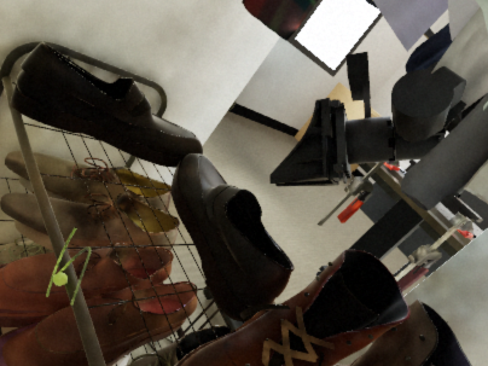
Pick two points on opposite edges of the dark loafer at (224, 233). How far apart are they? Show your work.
Physical size ≈ 10.8 cm
Endpoints: (197, 249), (262, 213)
Size in pixels = √((262 - 197)² + (249 - 213)²) = 74 px
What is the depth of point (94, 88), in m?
0.51
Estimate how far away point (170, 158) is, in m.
0.62
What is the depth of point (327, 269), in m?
0.36
